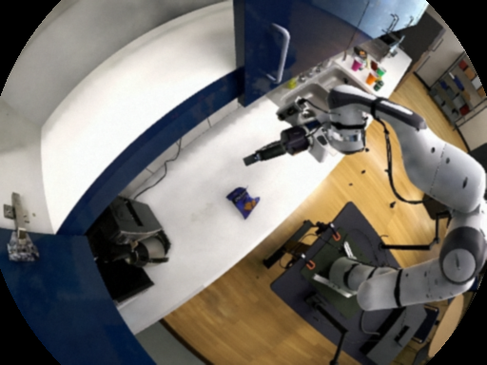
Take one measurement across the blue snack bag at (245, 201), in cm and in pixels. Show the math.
True size ≈ 11.8 cm
Edges: (235, 189), (252, 209)
Apparent size = √((252 - 235)² + (209 - 189)²) = 26 px
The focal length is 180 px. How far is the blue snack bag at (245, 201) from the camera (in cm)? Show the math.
Distance from the camera = focal length × true size / apparent size = 180 × 11.8 / 26 = 81.7 cm
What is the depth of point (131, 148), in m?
0.219
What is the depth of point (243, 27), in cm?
15.3
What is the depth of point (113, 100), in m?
0.236
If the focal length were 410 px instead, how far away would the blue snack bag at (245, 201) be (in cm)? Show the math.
Distance from the camera = focal length × true size / apparent size = 410 × 11.8 / 26 = 186.1 cm
